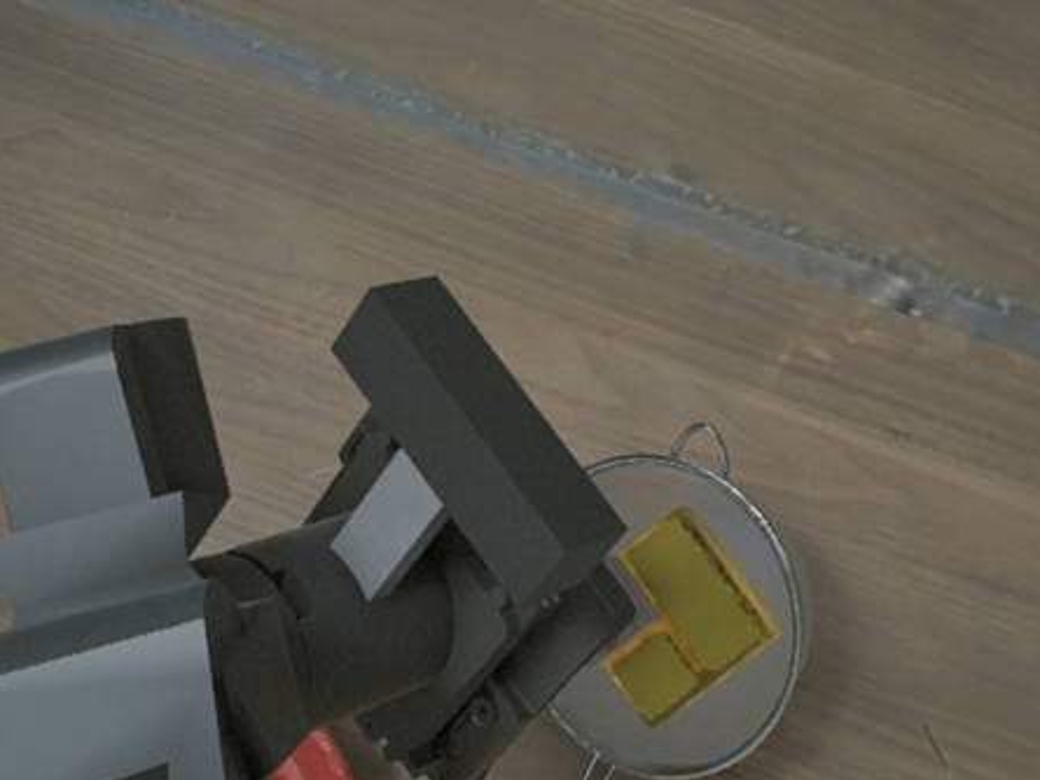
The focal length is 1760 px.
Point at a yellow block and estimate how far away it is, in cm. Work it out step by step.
Location: (695, 631)
Edges: (621, 552), (719, 682)
Apparent size = √((719 - 621)² + (682 - 552)²) = 163 px
Actual size ≈ 6.5 cm
Depth = focal length × actual size / apparent size = 1760 × 6.5 / 163 = 70.2 cm
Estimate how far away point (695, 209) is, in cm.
81.7
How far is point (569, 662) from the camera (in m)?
0.52
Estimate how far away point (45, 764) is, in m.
0.37
